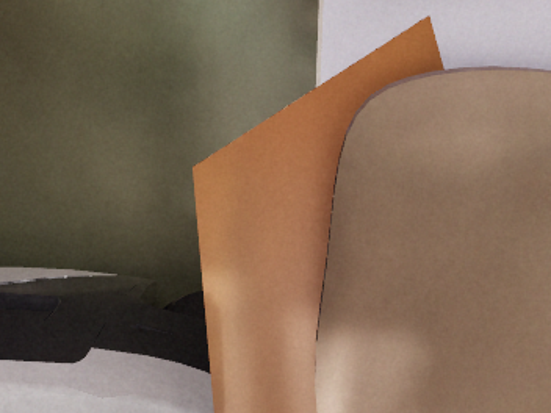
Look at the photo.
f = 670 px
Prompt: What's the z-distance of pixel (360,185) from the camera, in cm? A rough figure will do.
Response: 10cm.

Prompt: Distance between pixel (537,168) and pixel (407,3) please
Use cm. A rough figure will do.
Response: 3cm.

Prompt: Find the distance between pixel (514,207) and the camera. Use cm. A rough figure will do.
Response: 10cm.

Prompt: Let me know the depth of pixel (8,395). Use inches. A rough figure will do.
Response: 26in.

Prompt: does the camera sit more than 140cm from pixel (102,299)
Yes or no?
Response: No.

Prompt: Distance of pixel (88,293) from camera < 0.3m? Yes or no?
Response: No.

